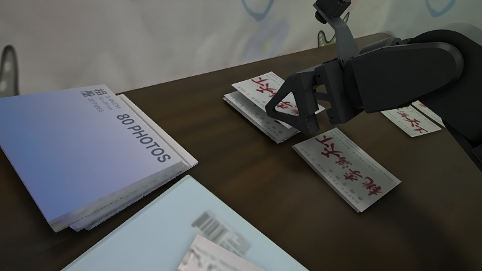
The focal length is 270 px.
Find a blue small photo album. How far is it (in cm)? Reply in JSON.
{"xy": [45, 131], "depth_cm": 24.0}
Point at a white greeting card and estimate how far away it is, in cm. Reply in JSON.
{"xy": [363, 185], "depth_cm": 31.9}
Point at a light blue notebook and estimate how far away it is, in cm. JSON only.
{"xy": [144, 245], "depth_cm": 20.5}
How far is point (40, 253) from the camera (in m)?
0.20
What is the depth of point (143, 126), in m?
0.29
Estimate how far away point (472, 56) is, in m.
0.20
